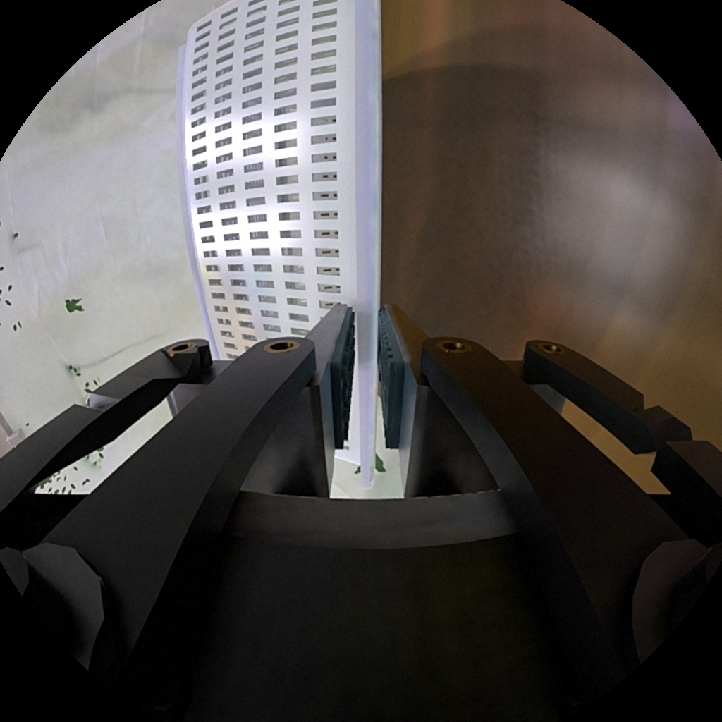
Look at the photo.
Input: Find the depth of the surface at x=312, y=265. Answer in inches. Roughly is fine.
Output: ~4 inches
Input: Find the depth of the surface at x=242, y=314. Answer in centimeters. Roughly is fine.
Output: ~13 centimeters
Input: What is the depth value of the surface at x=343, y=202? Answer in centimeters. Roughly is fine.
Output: ~9 centimeters
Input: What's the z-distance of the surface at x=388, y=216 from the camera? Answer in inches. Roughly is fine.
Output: ~12 inches
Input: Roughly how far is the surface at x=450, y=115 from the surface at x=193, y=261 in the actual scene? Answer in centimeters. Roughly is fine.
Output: ~25 centimeters
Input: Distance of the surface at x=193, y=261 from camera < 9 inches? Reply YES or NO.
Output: YES
